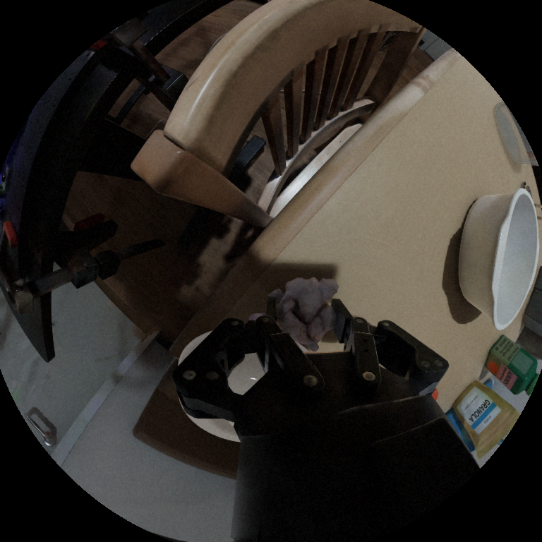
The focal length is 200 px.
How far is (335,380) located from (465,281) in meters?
0.271

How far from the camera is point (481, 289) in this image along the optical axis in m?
0.151

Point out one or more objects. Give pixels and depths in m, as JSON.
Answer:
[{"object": "white bowl", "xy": [488, 233], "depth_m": 0.133}, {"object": "wooden chair", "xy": [265, 53], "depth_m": 0.073}, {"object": "crumpled paper", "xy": [296, 318], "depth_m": 0.148}]

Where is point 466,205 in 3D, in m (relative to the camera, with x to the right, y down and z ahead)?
(0.281, -0.095, 0.175)

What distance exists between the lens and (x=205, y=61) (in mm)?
61

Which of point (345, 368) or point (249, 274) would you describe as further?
point (249, 274)

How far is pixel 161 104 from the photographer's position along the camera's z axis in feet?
2.410

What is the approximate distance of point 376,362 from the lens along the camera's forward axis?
0.245 feet

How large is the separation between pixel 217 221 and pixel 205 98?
910 millimetres

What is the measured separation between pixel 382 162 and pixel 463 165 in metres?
0.161

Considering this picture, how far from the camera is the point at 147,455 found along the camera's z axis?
17.46 inches

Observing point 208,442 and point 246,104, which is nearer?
point 246,104

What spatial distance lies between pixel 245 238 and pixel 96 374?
3.533 ft

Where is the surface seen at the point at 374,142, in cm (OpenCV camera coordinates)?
(11.1, -13.8, 16.2)

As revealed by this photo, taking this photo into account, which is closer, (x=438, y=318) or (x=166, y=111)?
(x=438, y=318)

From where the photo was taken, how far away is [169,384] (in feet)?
2.236

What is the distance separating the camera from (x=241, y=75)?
0.076 metres

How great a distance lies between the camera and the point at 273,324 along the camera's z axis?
11.3cm
